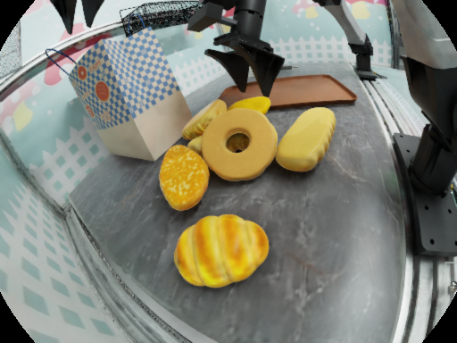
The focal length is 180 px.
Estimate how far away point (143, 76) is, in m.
0.311
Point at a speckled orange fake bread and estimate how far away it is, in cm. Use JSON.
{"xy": [189, 171], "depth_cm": 22.0}
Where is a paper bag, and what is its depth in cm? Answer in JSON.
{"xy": [131, 118], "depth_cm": 28.9}
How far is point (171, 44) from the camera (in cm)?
65.6
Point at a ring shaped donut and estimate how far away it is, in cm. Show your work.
Location: (234, 169)
Opposite edges: (213, 170), (265, 117)
Apparent size = sqrt((265 - 213)**2 + (170 - 117)**2) = 74 px
True size ~ 9.9 cm
Distance from the camera = focal length * true size / apparent size = 180 * 9.9 / 74 = 24.1 cm
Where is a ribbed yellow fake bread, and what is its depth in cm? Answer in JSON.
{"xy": [316, 133], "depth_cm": 20.4}
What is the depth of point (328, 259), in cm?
12.7
